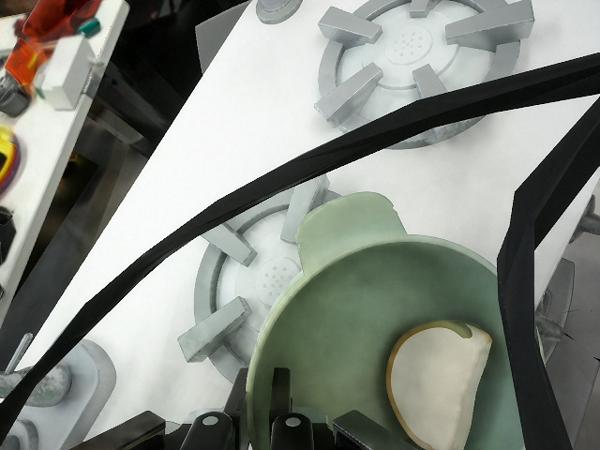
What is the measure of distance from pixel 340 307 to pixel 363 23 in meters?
0.195

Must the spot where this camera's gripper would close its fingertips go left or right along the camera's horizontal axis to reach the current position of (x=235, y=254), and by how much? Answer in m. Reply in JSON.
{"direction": "left", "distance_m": 0.025}

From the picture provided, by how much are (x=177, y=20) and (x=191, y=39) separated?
0.076m

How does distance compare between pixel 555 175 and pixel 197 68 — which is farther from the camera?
pixel 197 68

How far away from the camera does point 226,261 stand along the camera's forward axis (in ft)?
0.913

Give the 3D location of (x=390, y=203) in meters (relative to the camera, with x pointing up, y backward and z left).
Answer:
(0.008, -0.150, -0.033)

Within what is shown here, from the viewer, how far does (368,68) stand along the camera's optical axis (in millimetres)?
265

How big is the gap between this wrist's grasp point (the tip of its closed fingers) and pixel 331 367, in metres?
0.047

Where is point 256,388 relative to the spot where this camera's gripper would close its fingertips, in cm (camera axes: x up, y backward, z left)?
(0.5, 0.9, 0.3)

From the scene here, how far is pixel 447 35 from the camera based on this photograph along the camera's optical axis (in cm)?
25.1

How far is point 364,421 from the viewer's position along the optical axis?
0.119m

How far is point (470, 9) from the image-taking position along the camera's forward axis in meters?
0.273

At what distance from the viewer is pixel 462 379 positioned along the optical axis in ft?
0.565

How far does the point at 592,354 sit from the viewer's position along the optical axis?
15.10 inches

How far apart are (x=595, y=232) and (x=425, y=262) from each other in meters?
0.127

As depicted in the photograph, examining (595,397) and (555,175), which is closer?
(555,175)

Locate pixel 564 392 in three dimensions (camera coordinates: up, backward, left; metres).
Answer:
(-0.155, -0.379, -0.245)

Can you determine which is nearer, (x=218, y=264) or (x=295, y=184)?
(x=295, y=184)

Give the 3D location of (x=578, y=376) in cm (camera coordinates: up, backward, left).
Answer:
(-14.0, -38.0, -25.9)

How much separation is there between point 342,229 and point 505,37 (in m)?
0.184

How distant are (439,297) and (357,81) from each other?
0.147m

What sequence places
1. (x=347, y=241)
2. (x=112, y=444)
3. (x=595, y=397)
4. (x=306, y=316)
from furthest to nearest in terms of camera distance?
(x=595, y=397), (x=306, y=316), (x=347, y=241), (x=112, y=444)

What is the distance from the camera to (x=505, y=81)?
0.063 m

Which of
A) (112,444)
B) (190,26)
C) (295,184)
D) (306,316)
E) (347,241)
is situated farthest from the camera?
(190,26)

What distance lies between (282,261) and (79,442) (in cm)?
18.8

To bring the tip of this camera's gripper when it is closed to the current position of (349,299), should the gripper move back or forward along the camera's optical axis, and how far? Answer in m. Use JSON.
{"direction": "forward", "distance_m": 0.035}

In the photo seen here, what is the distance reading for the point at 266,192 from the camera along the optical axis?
0.277 ft
